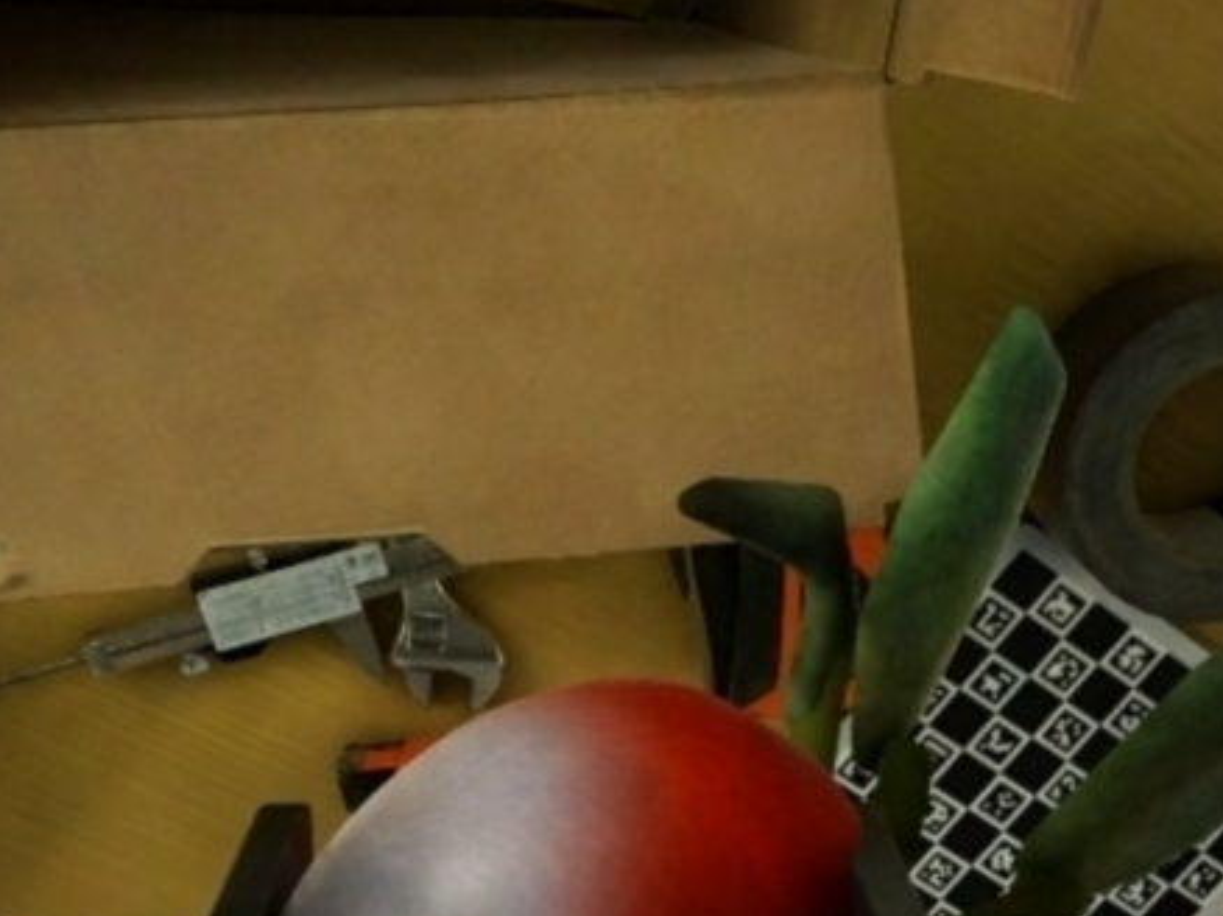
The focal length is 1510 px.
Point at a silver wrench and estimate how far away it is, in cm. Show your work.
Position in the image: (423, 654)
Opposite edges: (403, 617), (488, 702)
Size in pixels = √((488 − 403)² + (702 − 617)²) = 120 px
True size ≈ 4.8 cm
Depth = focal length × true size ÷ size in pixels = 1510 × 4.8 ÷ 120 = 60.4 cm
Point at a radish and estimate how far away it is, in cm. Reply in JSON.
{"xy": [618, 791], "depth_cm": 17.1}
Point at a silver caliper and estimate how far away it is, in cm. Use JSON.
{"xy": [230, 615], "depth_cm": 55.7}
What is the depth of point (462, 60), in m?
0.369
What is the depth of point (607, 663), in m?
0.593
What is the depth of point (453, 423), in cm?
28.4
